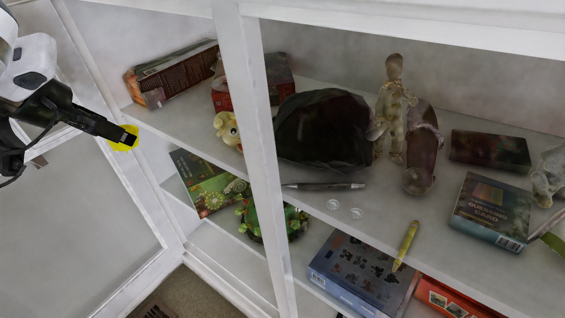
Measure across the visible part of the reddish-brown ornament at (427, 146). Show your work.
Actual size ~ 6.3 cm
Opposite edges: (406, 145), (441, 148)
Size in pixels = sqrt((441 - 406)**2 + (148 - 145)**2) = 35 px
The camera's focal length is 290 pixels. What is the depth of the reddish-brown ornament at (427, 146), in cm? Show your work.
Distance from the camera = focal length * actual size / size in pixels = 290 * 6.3 / 35 = 52.2 cm
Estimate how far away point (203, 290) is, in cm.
109.7
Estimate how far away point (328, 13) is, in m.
0.24
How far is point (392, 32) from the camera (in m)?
0.22
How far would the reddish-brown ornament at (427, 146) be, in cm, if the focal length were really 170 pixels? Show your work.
Distance from the camera = focal length * actual size / size in pixels = 170 * 6.3 / 35 = 30.6 cm
